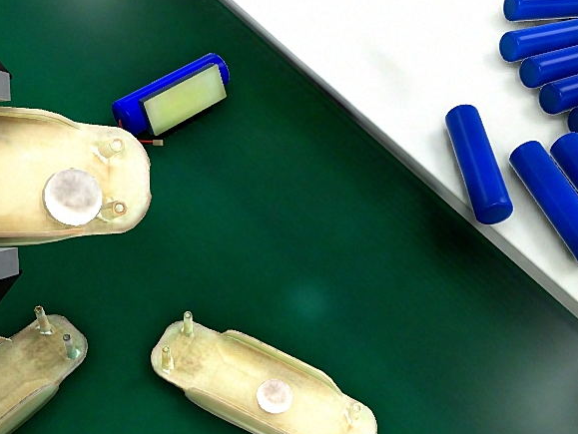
From the camera's point of view, which is nearer: the white disc at (71, 197) or the blue battery pack at (203, 91)?
(a) the white disc (b) the blue battery pack
(a)
If you measured straight from the white disc at (71, 197) to the surface at (351, 205) with a ruler, what would you get?
(a) 20cm (b) 9cm
(a)
What's the camera's distance to the cream cover at (35, 146)?
(a) 35cm (b) 4cm (c) 18cm (d) 9cm
(c)
Which is nearest the camera out of the surface at (298, 5) and the cream component at (187, 355)?
(a) the cream component at (187, 355) (b) the surface at (298, 5)
(a)
Of the surface at (305, 61) and the surface at (119, 248), which sits deeper in the scene?
(a) the surface at (119, 248) (b) the surface at (305, 61)
(b)
